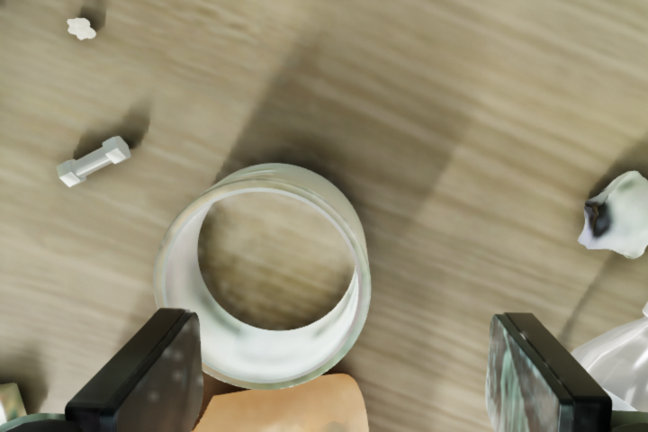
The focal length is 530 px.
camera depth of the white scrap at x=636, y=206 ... 234 millimeters
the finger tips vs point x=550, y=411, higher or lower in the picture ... higher
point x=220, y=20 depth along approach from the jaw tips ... 135 millimeters
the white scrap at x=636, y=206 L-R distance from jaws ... right by 128 millimeters
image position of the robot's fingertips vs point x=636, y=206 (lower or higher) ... lower
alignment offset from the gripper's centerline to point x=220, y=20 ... left by 53 millimeters and up by 83 millimeters
